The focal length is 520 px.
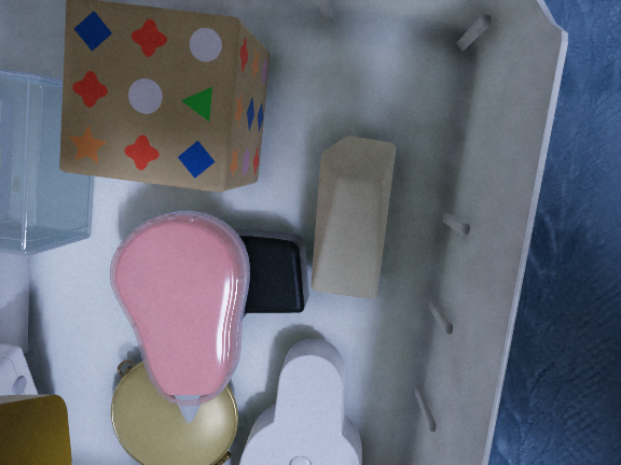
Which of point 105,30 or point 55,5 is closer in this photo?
point 105,30

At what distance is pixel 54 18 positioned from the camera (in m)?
0.228

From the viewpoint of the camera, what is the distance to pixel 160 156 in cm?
17.5

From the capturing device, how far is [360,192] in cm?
18.0

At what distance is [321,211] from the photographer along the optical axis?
19.5 centimetres

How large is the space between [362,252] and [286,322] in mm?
65

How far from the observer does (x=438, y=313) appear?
0.208m

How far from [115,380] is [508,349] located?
185 millimetres

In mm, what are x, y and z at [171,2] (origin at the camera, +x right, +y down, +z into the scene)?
(-57, -95, 221)

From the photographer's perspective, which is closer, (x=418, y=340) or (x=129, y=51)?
(x=129, y=51)

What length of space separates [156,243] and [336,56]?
4.13 inches

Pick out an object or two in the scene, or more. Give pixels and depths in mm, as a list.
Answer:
- brown patterned cube (168,121): 172 mm
- beige block (361,197): 181 mm
- clear plastic case (0,209): 194 mm

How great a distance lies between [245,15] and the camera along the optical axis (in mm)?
219

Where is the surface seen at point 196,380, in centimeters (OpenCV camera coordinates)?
(-4.3, 5.6, 20.3)

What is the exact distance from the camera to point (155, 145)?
6.86 inches

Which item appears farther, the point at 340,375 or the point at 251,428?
the point at 251,428

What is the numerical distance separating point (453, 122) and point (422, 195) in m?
0.033

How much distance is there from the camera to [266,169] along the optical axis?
0.228m
